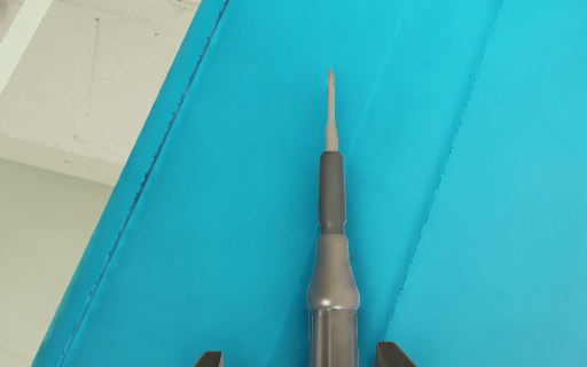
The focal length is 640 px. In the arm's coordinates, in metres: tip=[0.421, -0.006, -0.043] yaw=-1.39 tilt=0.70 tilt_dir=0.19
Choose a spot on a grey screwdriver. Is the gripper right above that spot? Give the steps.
Grey screwdriver: at (335, 315)
Going straight down, the gripper lands at: (296, 366)
Offset right in the picture ≈ 0.008 m
Offset up in the picture ≈ 0.010 m
Picture right, in the arm's axes = (cos(yaw), sin(yaw)) = (cos(-1.39), sin(-1.39)) = (0.180, -0.984)
Picture up, in the arm's axes = (-sin(yaw), cos(yaw)) = (0.984, 0.180)
Move = offset right · picture right + offset up · picture up = 0.008 · (0.180, -0.984) + 0.010 · (0.984, 0.180) = (0.011, -0.006) m
Target = tip + move = (0.421, -0.006) + (0.011, -0.006) = (0.432, -0.012) m
Length of the move = √(0.011² + (-0.006)²) = 0.013 m
Lined up (within 0.02 m)? 0.013 < 0.02, so yes
